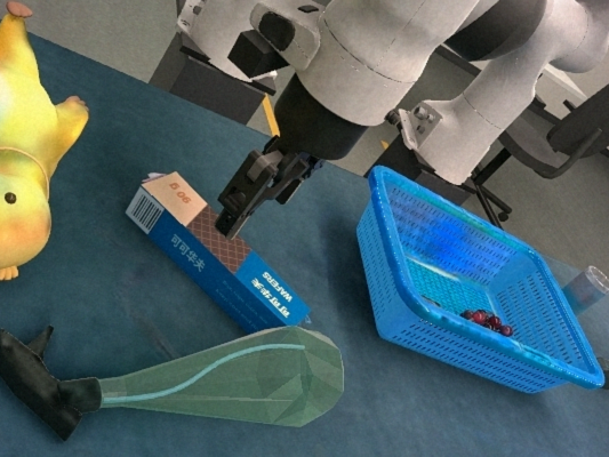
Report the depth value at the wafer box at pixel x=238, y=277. 23.7 inches
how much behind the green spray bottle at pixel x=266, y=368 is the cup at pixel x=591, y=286 21.1 inches
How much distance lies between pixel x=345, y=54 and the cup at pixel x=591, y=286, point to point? 30.9 inches
